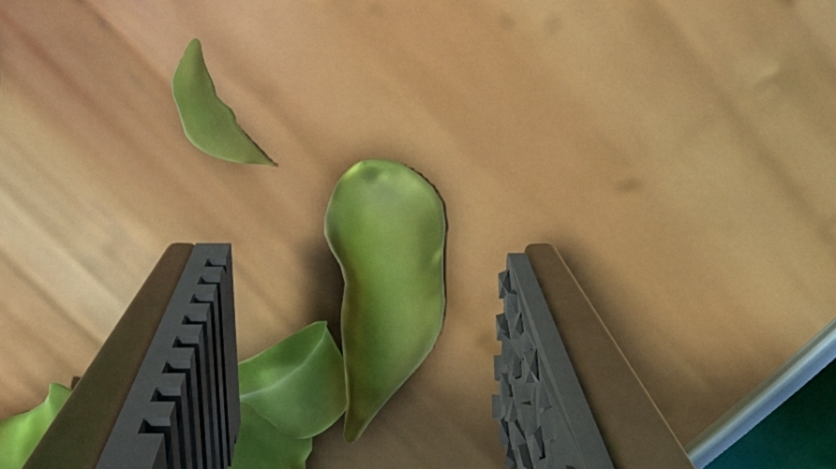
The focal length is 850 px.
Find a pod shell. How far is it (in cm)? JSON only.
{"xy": [397, 268], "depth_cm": 13.3}
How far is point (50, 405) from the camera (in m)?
0.142
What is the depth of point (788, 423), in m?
0.221
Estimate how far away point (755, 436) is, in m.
0.224
